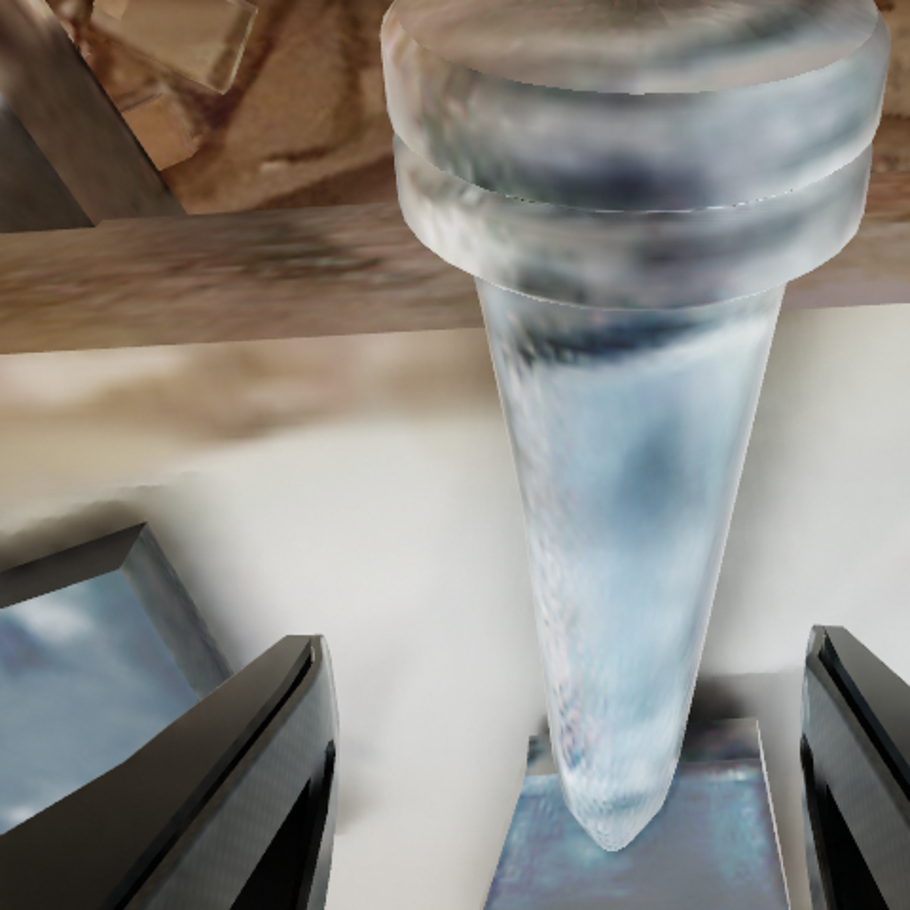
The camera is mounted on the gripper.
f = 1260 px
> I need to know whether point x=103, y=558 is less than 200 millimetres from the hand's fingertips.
yes
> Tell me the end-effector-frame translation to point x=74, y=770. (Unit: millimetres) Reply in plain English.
Should be 70 millimetres to the left, 35 millimetres down and 23 millimetres forward.
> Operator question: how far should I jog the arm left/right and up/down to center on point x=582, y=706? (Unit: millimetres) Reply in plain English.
Approximately 1 millimetre to the right and 15 millimetres down.
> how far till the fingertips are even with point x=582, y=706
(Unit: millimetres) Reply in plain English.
14 millimetres more.
